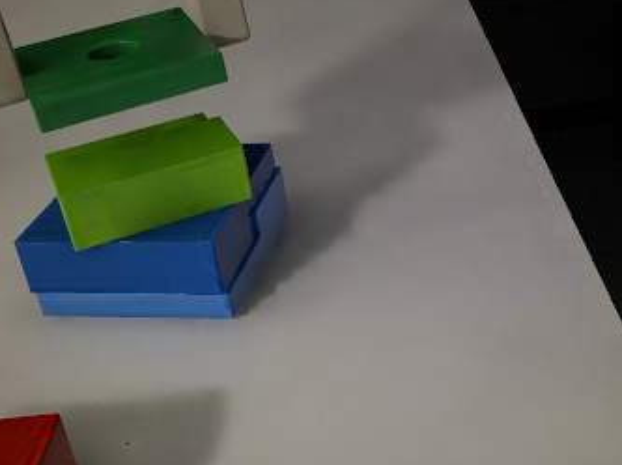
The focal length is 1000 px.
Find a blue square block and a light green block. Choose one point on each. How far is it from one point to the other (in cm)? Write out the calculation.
Blue square block: at (141, 264), depth: about 32.5 cm
Light green block: at (133, 187), depth: about 31.8 cm
Gap across the image: about 2.5 cm
Depth gap = 32.5 - 31.8 = 0.7 cm
Straight-line distance = sqrt(gap across the image^2 + depth gap^2) = sqrt(2.5^2 + 0.7^2) = 2.6 cm
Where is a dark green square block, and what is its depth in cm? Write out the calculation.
Position in the image: (150, 45)
Edge pixels: (27, 91), (208, 40)
Size in the image = sqrt((208 - 27)^2 + (91 - 40)^2) = 188 px
Real size: about 5.8 cm
Depth = focal length * real size / size in the image = 1000 * 5.8 / 188 = 30.9 cm
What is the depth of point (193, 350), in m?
0.318
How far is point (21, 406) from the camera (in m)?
0.302
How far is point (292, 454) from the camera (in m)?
0.272
